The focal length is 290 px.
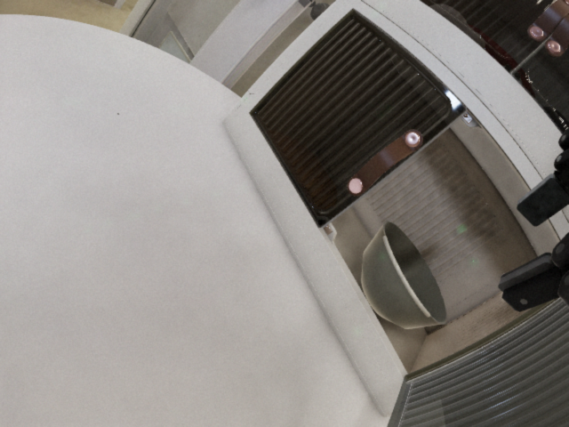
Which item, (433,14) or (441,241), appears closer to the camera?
(433,14)

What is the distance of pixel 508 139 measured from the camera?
200mm

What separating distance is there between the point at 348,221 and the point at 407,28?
34.3cm

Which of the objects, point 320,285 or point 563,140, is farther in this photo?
point 320,285

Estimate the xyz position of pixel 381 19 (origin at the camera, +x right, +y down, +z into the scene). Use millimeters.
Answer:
(114, -228, 269)

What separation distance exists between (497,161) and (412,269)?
23.1 centimetres

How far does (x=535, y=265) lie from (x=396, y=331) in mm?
337

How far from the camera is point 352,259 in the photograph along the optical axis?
42.7 cm

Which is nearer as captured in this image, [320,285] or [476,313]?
[320,285]

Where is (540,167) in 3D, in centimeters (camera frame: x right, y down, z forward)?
(23.0, -4.1, 18.3)

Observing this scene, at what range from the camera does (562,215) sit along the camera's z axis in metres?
0.168

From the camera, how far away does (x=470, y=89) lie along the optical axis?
0.220 metres

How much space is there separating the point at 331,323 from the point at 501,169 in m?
0.300

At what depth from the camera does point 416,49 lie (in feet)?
0.815

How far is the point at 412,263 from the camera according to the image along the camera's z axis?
453 mm

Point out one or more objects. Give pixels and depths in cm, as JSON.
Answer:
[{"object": "bowl", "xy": [393, 261], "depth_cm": 32.0}]

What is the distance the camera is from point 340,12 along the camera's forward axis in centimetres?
30.1

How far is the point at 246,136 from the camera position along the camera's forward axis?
38.6 centimetres
